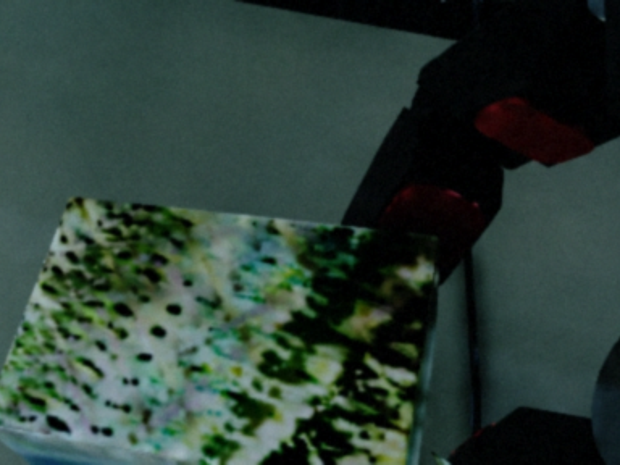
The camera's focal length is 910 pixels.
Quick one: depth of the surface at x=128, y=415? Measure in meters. 0.286 m
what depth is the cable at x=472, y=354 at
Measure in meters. 0.418 m
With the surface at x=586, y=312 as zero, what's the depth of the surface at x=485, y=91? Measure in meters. -0.153 m
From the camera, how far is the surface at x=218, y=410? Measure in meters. 0.284 m
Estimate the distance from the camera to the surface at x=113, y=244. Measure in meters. 0.321 m
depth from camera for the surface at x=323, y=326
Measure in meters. 0.294 m
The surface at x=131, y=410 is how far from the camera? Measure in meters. 0.287 m
